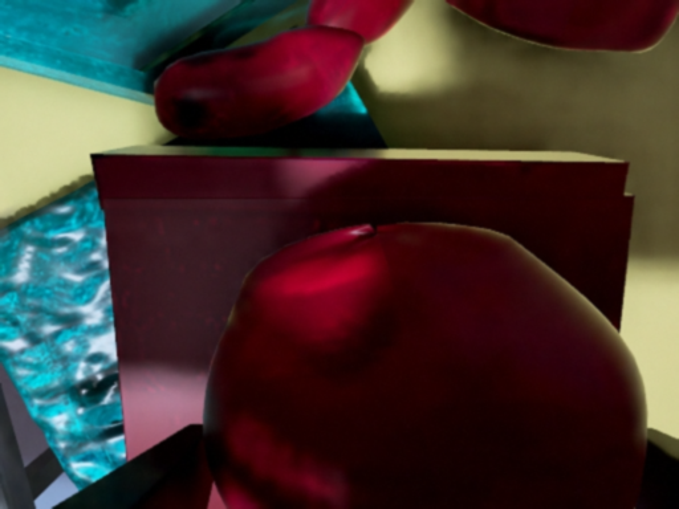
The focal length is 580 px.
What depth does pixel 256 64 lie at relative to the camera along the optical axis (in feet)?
0.398

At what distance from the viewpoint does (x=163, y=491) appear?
0.082 metres

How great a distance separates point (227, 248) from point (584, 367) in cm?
7.6

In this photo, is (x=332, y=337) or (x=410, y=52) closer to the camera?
(x=332, y=337)

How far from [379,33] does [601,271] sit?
7.3 cm

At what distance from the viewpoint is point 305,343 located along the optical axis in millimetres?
83

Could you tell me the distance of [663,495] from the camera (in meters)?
0.092

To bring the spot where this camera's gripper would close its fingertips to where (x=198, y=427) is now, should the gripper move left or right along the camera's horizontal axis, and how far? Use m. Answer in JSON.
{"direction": "left", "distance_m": 0.037}

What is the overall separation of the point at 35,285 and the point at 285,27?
0.096 m

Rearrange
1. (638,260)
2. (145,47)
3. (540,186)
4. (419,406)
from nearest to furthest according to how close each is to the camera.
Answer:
(419,406) → (540,186) → (145,47) → (638,260)

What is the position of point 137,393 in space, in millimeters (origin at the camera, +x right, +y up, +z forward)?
(-46, -32, 134)

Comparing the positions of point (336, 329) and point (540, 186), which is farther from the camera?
point (540, 186)

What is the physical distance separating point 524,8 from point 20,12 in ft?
0.396

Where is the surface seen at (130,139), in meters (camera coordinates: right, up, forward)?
(-0.060, 0.033, 0.167)

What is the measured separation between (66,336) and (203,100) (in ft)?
0.254

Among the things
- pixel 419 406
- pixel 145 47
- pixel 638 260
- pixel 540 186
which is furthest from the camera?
pixel 638 260

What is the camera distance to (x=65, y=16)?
0.474 ft

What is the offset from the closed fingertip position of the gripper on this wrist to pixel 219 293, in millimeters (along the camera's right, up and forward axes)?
(-39, 28, 21)

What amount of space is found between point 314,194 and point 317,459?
60mm

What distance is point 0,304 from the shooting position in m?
0.155

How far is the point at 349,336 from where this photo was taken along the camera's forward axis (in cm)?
8.1

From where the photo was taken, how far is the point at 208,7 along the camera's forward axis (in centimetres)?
14.4

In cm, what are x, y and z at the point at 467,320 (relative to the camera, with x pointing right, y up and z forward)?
(1.7, -0.9, 7.9)

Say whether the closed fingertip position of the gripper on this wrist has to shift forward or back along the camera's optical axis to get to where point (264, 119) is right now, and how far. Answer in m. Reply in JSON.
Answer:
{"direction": "forward", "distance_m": 0.020}

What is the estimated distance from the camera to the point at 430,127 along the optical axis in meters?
0.166

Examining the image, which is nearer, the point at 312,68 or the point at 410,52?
the point at 312,68

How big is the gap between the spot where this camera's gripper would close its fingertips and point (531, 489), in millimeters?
34
